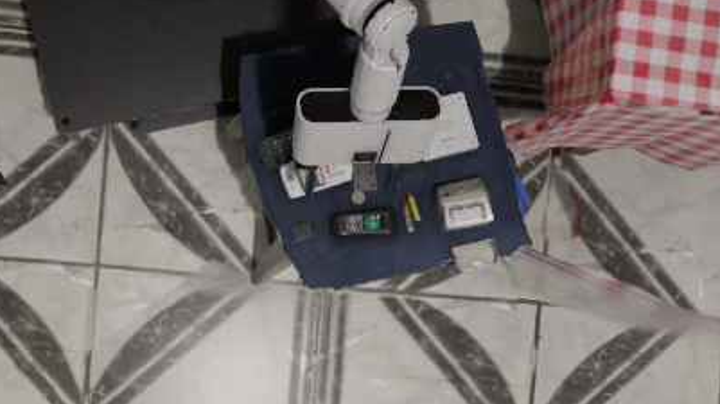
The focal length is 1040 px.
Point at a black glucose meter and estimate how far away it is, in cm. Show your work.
Pixel: (383, 221)
Opposite edges: (329, 223), (396, 223)
Size in pixels = 396 - 329 = 67 px
Real size ≈ 9.7 cm
Distance from the camera = focal length · real size / size in pixels = 1040 · 9.7 / 67 = 150.6 cm
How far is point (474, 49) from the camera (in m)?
1.538
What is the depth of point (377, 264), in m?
1.508
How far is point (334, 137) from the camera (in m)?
1.165
